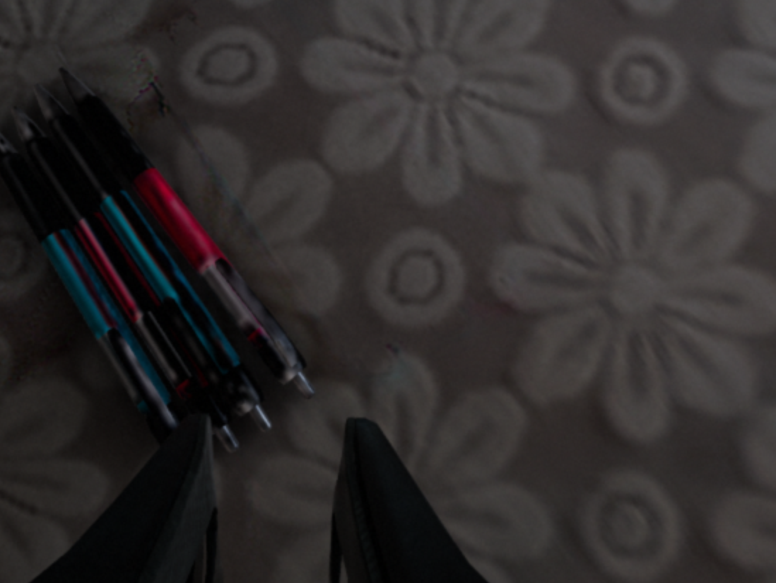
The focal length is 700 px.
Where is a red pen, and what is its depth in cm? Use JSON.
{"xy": [167, 337], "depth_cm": 22.2}
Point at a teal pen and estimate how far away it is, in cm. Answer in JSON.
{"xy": [112, 330], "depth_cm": 22.1}
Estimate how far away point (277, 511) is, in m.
0.22
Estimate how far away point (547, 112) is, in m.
0.24
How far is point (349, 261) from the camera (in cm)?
23.3
